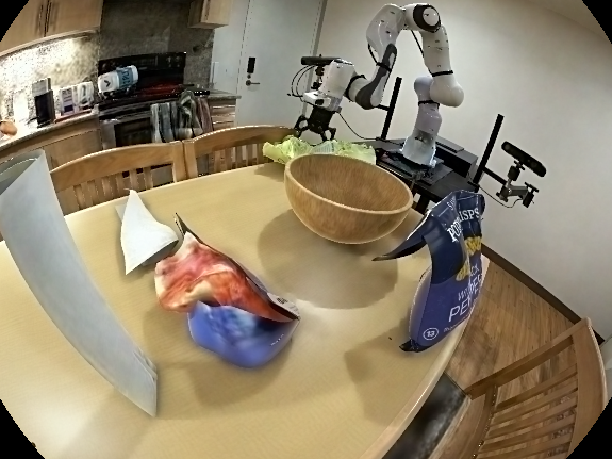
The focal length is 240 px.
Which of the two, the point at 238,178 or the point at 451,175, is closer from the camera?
the point at 238,178

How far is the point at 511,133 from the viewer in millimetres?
1448

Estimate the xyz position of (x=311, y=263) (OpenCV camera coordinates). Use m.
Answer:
(0.010, 0.064, 0.456)

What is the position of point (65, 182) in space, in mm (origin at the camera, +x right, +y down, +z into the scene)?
(-624, -113, 402)

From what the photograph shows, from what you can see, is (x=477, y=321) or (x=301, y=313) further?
(x=477, y=321)

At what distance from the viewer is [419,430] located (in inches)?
17.37

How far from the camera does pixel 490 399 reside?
440mm

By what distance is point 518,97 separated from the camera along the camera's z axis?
126.8cm

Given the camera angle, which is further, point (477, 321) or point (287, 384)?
point (477, 321)

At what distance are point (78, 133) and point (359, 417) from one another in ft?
5.841

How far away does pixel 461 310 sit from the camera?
11.49 inches

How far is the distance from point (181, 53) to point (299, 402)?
230.0cm

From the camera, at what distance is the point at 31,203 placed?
2.52 inches

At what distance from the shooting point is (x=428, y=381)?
0.283m

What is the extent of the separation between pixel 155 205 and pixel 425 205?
1622 mm

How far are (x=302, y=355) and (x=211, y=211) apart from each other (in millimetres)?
378

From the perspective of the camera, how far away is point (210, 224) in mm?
495
